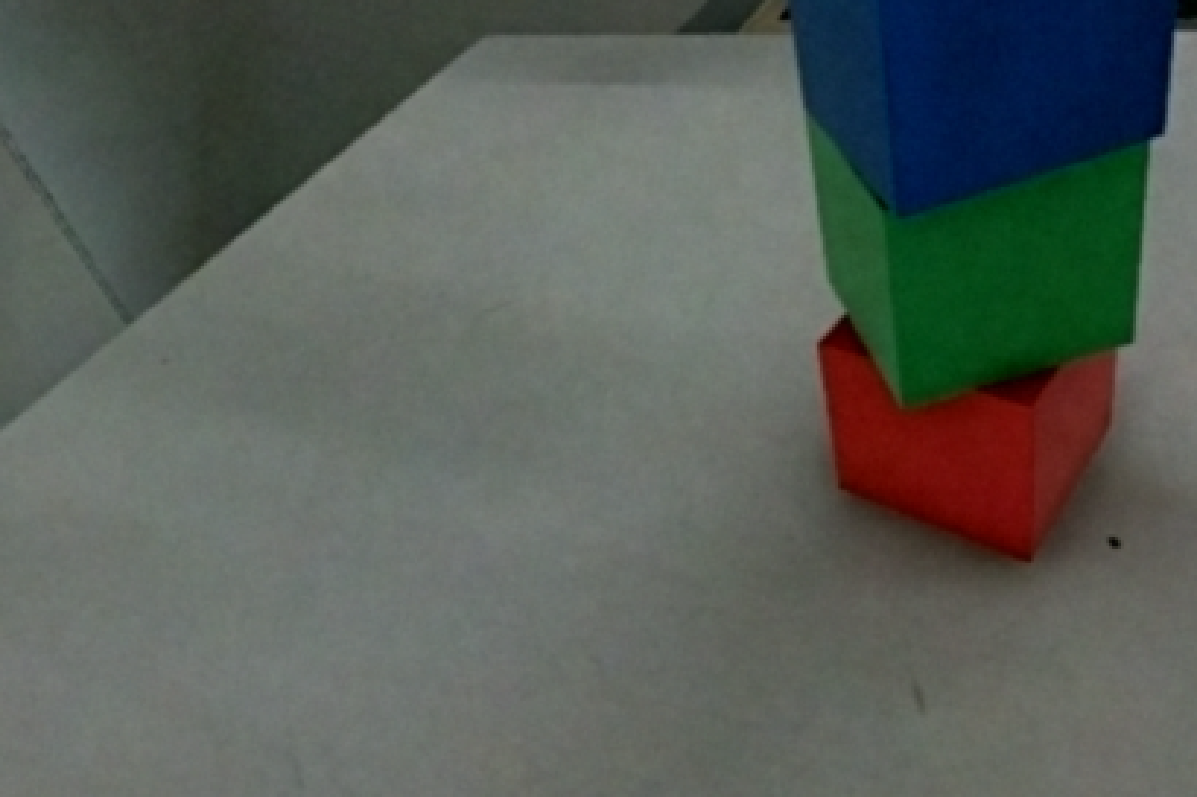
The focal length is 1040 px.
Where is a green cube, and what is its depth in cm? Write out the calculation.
Position in the image: (950, 284)
Endpoints: (826, 259), (1138, 283)
Size in pixels = sqrt((1138 - 826)^2 + (283 - 259)^2) = 313 px
True size: about 6.4 cm
Distance = focal length * true size / size in pixels = 1040 * 6.4 / 313 = 21.3 cm
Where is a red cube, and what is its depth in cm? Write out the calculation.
Position in the image: (941, 451)
Endpoints: (829, 423), (1091, 459)
Size in pixels = sqrt((1091 - 829)^2 + (459 - 423)^2) = 264 px
True size: about 6.3 cm
Distance = focal length * true size / size in pixels = 1040 * 6.3 / 264 = 24.8 cm
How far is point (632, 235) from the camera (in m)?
0.388
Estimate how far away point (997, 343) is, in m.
0.209
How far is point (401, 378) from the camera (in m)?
0.352
